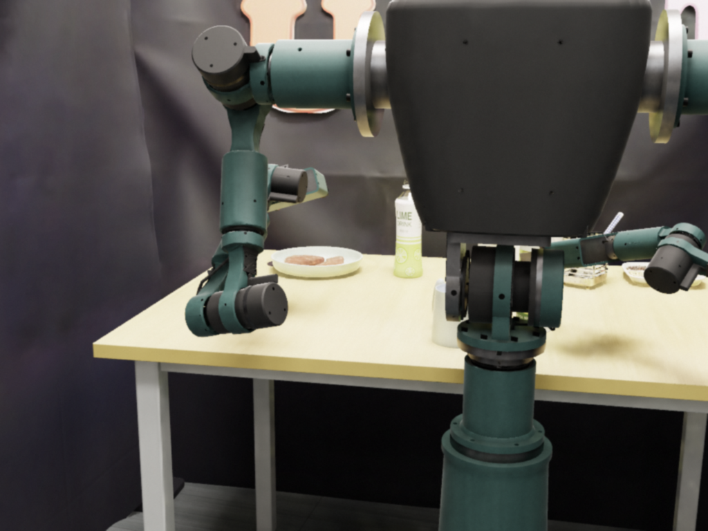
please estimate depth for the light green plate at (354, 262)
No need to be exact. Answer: 192 cm
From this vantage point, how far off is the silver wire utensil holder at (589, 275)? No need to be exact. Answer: 182 cm
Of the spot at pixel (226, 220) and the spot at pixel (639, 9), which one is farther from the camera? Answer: the spot at pixel (226, 220)
